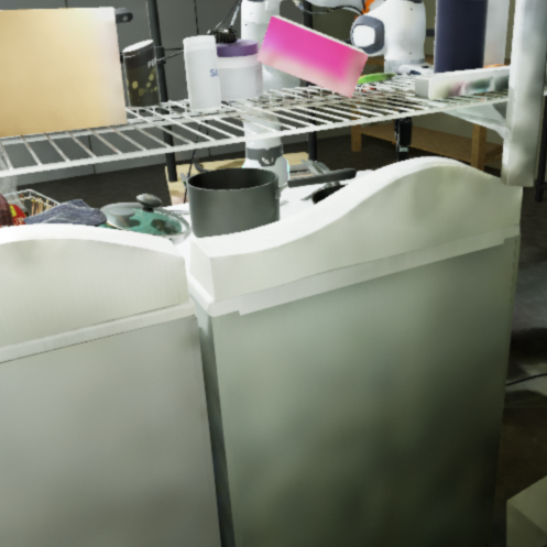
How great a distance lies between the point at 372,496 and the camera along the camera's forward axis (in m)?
1.296

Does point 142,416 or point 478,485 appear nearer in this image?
point 142,416

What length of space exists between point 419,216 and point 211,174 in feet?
1.495

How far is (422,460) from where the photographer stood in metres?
1.329

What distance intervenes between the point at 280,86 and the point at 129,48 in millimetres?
975

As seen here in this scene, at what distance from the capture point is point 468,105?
0.782m

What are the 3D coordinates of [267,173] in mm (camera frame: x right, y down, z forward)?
(-12, -214, 1241)

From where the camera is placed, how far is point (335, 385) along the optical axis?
1.139 metres

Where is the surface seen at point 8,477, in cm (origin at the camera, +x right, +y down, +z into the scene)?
(-39.8, 30.4, 91.9)

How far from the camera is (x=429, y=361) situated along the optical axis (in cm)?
123.0

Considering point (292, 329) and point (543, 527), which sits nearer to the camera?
point (292, 329)

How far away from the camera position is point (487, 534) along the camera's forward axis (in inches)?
60.89

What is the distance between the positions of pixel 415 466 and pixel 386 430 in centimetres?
14.8

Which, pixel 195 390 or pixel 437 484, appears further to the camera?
pixel 437 484

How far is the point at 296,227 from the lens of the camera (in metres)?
1.023

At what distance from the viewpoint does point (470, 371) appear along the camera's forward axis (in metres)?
1.298

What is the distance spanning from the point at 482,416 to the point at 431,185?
23.86 inches
